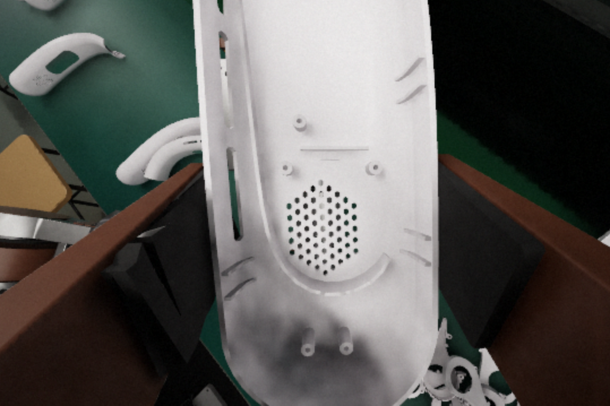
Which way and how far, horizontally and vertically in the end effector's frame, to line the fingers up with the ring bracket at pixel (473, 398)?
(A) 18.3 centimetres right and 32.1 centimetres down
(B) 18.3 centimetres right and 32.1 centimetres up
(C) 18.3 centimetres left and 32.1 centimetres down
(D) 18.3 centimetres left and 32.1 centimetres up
A

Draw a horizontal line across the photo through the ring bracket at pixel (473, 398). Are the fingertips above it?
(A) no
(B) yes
B

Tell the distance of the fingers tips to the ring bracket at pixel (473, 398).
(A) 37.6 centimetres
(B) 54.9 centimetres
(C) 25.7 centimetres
A

